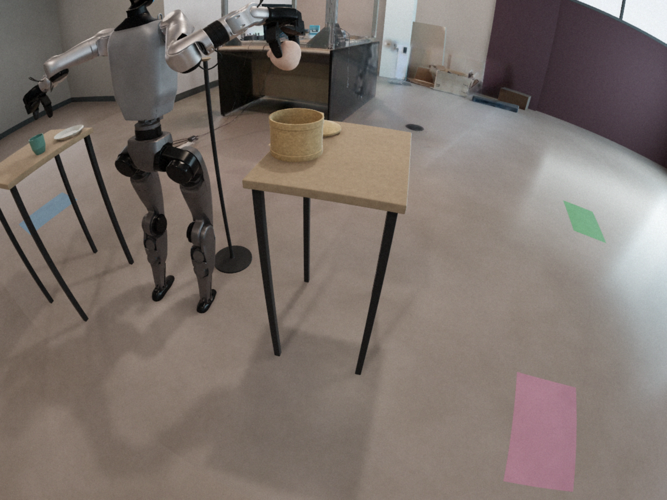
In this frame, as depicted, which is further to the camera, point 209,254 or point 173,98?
point 209,254

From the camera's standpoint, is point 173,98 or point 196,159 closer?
point 173,98

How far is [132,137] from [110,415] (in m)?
0.95

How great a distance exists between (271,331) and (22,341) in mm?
1258

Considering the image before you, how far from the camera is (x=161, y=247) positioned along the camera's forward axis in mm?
1243

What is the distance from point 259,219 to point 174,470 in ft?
2.71

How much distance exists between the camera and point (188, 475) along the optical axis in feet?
2.58

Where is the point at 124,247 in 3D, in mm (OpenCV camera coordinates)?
(-1007, -14, 1384)

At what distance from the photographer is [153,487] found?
732 millimetres

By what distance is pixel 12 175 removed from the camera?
0.73m

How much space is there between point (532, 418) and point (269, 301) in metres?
1.03

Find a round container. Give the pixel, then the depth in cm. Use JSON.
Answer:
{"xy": [291, 130], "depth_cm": 69.9}

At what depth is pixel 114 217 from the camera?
1.28 m

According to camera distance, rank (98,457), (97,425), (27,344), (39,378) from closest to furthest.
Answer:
(98,457)
(97,425)
(39,378)
(27,344)

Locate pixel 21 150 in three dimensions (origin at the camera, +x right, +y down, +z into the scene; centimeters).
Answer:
(-130.6, -41.7, 90.2)

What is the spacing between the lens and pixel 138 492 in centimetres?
70.8

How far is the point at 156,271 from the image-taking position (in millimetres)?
1278

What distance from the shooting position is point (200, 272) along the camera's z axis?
121.8 cm
